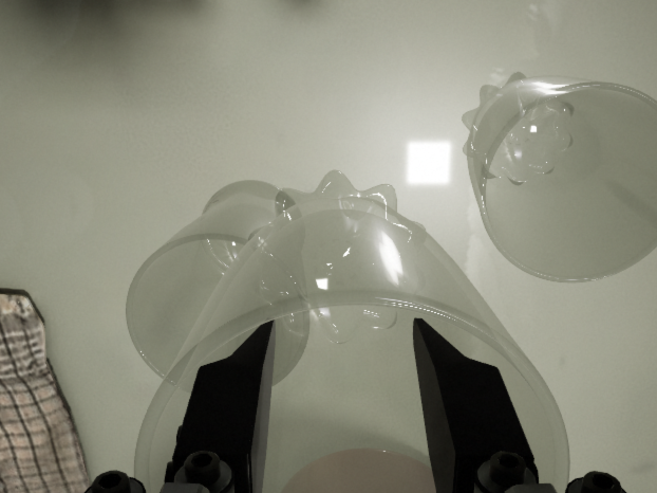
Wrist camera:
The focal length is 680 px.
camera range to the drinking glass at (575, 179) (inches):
12.6
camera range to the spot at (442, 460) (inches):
4.9
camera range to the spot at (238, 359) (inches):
5.4
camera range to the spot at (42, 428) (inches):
16.5
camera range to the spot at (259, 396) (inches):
4.9
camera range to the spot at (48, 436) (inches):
16.5
